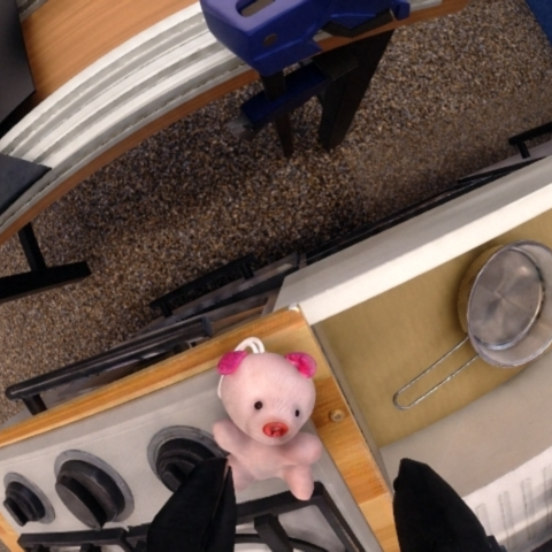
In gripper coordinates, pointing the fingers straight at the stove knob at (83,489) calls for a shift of 0.131 m left and 0.063 m down.
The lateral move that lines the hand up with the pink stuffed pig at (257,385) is 0.022 m left.
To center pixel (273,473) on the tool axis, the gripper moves 0.017 m left and 0.027 m down.
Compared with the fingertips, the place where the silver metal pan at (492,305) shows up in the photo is higher.
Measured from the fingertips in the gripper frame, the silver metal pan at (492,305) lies 0.148 m right, 0.019 m up and 0.161 m forward.
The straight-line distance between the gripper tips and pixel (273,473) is 0.050 m.
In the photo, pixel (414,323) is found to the right of the gripper.
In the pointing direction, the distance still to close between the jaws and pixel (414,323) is 0.162 m.
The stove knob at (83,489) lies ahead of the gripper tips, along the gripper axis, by 0.044 m.
